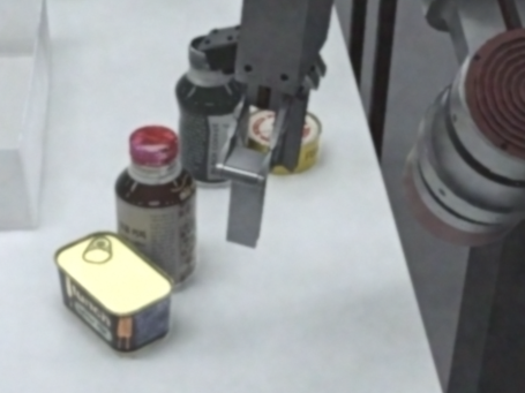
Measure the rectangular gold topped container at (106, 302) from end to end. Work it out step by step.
Actual span ~ 11.1 cm
Endpoints: (65, 244), (166, 337)
Span in pixels = sqrt((166 - 65)**2 + (337 - 244)**2) = 137 px
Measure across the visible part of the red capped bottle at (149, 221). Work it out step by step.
Actual span ~ 6.5 cm
Endpoints: (115, 222), (197, 220)
Span in pixels = sqrt((197 - 115)**2 + (222 - 220)**2) = 82 px
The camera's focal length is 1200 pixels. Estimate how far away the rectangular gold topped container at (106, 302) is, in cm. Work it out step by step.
Depth = focal length * actual span / span in pixels = 1200 * 11.1 / 137 = 97.2 cm
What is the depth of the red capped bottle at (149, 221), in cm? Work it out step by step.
Depth = focal length * actual span / span in pixels = 1200 * 6.5 / 82 = 95.1 cm
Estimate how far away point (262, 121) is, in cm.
115.3
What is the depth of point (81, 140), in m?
1.17
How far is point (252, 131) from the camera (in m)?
1.14
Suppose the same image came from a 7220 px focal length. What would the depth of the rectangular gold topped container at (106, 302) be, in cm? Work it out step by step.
Depth = focal length * actual span / span in pixels = 7220 * 11.1 / 137 = 585.0 cm
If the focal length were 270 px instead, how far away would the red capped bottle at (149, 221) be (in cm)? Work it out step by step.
Depth = focal length * actual span / span in pixels = 270 * 6.5 / 82 = 21.4 cm
